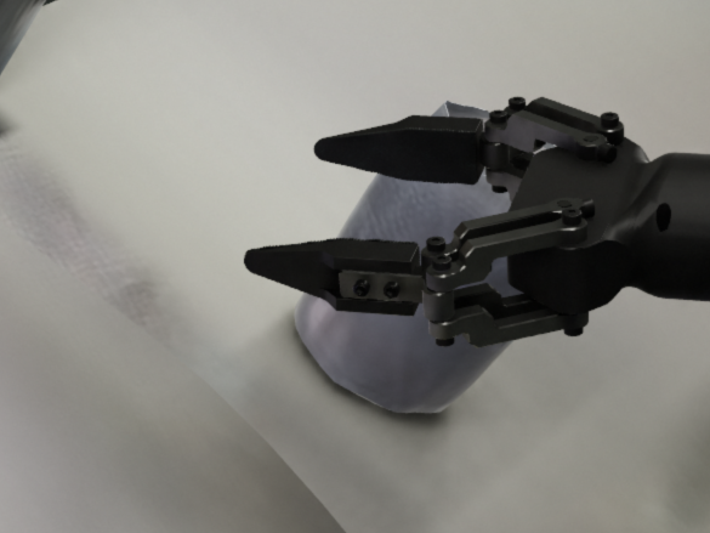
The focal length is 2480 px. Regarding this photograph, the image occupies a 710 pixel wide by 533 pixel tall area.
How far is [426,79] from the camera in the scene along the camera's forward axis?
1.39 meters

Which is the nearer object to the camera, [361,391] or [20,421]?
[20,421]

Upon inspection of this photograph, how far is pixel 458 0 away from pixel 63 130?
1.362 feet

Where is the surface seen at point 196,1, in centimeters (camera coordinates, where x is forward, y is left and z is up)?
(130.8, 8.4, 13.9)

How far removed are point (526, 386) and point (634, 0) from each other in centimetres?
52.1

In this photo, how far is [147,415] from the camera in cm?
101.4

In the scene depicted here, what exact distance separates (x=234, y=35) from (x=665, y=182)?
0.53 meters

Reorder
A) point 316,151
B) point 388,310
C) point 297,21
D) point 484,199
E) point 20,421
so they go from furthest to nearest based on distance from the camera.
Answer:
1. point 297,21
2. point 484,199
3. point 20,421
4. point 316,151
5. point 388,310

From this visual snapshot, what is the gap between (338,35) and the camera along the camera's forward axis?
1370mm

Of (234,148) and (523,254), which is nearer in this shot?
(523,254)

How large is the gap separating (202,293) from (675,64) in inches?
23.29

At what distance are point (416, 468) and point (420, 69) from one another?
36.1cm

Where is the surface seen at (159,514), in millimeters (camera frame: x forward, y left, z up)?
(971, 76, -97)

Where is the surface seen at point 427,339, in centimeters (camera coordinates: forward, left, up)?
(108.0, -3.2, -3.2)

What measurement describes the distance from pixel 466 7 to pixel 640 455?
0.38 metres

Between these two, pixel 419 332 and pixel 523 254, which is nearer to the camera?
pixel 523 254

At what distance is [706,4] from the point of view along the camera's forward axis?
5.651 feet

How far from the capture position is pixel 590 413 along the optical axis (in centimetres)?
121.4

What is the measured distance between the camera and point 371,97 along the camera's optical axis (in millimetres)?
1337

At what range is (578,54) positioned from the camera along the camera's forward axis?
1.53 m

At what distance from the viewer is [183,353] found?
1.06 metres

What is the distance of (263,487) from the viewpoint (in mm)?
1022

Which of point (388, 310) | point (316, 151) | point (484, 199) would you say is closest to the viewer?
point (388, 310)
